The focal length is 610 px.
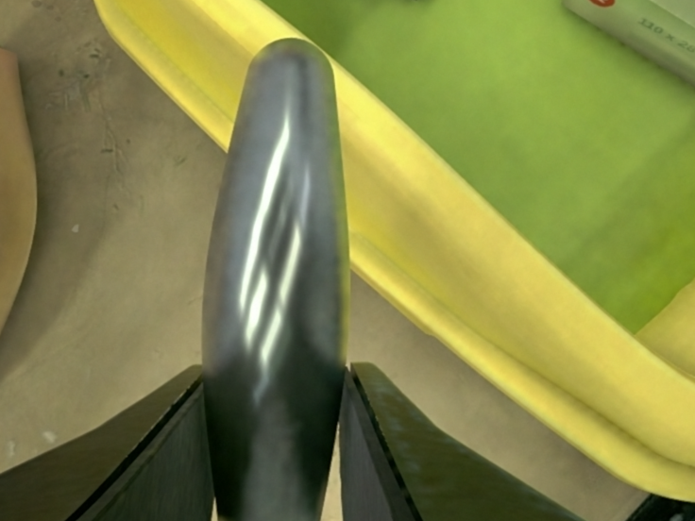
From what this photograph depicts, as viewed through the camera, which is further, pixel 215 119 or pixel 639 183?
pixel 639 183

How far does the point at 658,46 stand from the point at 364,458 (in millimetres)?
309

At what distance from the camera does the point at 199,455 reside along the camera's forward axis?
83mm

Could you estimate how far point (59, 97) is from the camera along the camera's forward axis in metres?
0.330

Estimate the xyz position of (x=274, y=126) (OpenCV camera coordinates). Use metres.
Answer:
(-0.009, -0.017, 0.077)

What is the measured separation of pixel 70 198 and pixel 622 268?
0.953 feet

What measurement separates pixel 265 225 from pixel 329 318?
1.4 centimetres

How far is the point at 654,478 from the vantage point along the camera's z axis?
0.221 meters

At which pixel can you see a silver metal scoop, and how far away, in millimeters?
(300, 254), 74 millimeters

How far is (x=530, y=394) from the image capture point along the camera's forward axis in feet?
0.728

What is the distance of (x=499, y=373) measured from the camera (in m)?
0.223

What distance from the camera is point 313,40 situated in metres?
0.324

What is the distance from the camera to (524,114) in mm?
319

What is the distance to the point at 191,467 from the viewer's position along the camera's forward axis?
0.078 meters

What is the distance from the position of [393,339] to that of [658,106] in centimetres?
17.9

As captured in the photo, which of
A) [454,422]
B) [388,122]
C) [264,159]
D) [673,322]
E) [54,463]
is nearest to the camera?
[54,463]

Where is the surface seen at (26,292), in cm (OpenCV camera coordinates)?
(-17.4, 1.7, 32.2)

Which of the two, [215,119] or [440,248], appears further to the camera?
[215,119]
